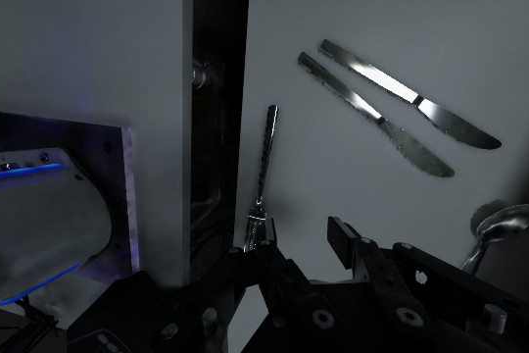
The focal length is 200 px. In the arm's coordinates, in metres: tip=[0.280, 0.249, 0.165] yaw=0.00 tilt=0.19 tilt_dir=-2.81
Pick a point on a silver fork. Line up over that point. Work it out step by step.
Silver fork: at (260, 218)
Where the gripper would land: (298, 189)
Gap right in the picture ≈ -0.053 m
Gap up in the picture ≈ -0.042 m
Picture right, in the arm's axes = (cos(yaw), sin(yaw)) = (cos(0.00), sin(0.00)) = (1.000, 0.000)
Picture up, in the arm's axes = (-sin(yaw), cos(yaw)) = (0.000, 1.000)
Move = gap right × picture right + gap up × picture up = -0.053 × (1.000, 0.000) + (-0.042) × (0.000, 1.000) = (-0.053, -0.042) m
New position = tip + move = (0.280, 0.249) + (-0.053, -0.042) = (0.227, 0.207) m
Distance to move = √((-0.053)² + (-0.042)²) = 0.068 m
Lined up to begin with (within 0.02 m)? 0.068 ≥ 0.02, so no
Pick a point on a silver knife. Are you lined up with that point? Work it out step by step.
Silver knife: at (421, 157)
Where the gripper would land: (298, 189)
Gap right in the picture ≈ 0.133 m
Gap up in the picture ≈ 0.042 m
Picture right, in the arm's axes = (cos(yaw), sin(yaw)) = (cos(0.00), sin(0.00)) = (1.000, 0.000)
Picture up, in the arm's axes = (-sin(yaw), cos(yaw)) = (0.000, 1.000)
Move = gap right × picture right + gap up × picture up = 0.133 × (1.000, 0.000) + 0.042 × (0.000, 1.000) = (0.133, 0.042) m
New position = tip + move = (0.280, 0.249) + (0.133, 0.042) = (0.413, 0.291) m
Distance to move = √(0.133² + 0.042²) = 0.139 m
Lined up (within 0.02 m)? 0.139 ≥ 0.02, so no
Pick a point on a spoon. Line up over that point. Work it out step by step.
Spoon: at (494, 230)
Where the gripper would land: (298, 189)
Gap right in the picture ≈ 0.219 m
Gap up in the picture ≈ -0.043 m
Picture right, in the arm's axes = (cos(yaw), sin(yaw)) = (cos(0.00), sin(0.00)) = (1.000, 0.000)
Picture up, in the arm's axes = (-sin(yaw), cos(yaw)) = (0.000, 1.000)
Move = gap right × picture right + gap up × picture up = 0.219 × (1.000, 0.000) + (-0.043) × (0.000, 1.000) = (0.219, -0.043) m
New position = tip + move = (0.280, 0.249) + (0.219, -0.043) = (0.499, 0.206) m
Distance to move = √(0.219² + (-0.043)²) = 0.223 m
Lined up to begin with (within 0.02 m)? 0.223 ≥ 0.02, so no
